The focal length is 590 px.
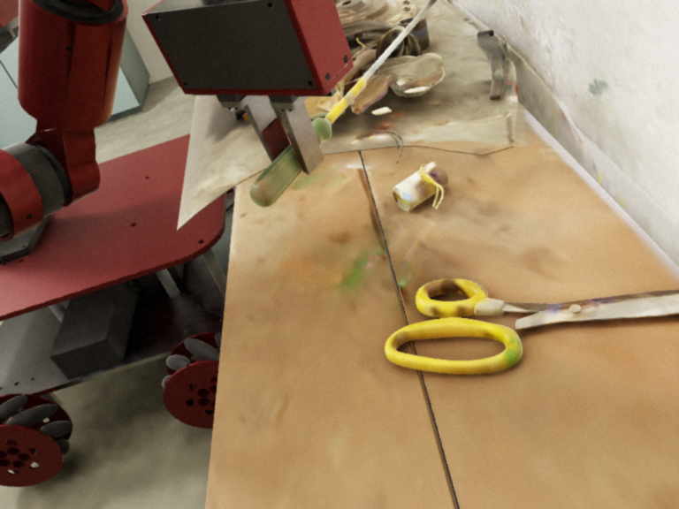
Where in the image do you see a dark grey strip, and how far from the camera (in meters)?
[490, 48], 0.831 meters

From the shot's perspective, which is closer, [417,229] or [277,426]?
[277,426]

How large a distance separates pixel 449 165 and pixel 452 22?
0.463m

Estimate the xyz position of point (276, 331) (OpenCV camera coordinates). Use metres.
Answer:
(-0.053, 0.065, 0.496)

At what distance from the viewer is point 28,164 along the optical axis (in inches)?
19.10

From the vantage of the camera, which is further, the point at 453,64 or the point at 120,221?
the point at 120,221

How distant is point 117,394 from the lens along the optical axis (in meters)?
1.264

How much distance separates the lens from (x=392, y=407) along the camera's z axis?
1.318 ft

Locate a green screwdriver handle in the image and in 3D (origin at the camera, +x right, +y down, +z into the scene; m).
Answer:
(263, 196), at (-0.063, -0.048, 0.494)

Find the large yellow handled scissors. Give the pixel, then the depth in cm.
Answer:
(614,308), 40.7 cm

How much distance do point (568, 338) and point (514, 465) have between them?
0.105 m

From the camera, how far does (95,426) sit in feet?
3.955

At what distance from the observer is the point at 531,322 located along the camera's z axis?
0.417 metres

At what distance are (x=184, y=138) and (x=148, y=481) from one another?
2.496ft

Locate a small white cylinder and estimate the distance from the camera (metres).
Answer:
(413, 189), 0.569 metres

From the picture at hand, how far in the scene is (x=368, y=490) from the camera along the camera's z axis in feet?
1.176

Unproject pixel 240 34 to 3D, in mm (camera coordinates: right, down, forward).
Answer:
(-72, -161, 431)

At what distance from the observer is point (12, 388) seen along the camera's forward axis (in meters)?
1.122

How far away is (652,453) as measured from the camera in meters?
0.329

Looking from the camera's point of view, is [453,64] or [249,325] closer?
[249,325]

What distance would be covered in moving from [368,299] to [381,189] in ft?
0.563
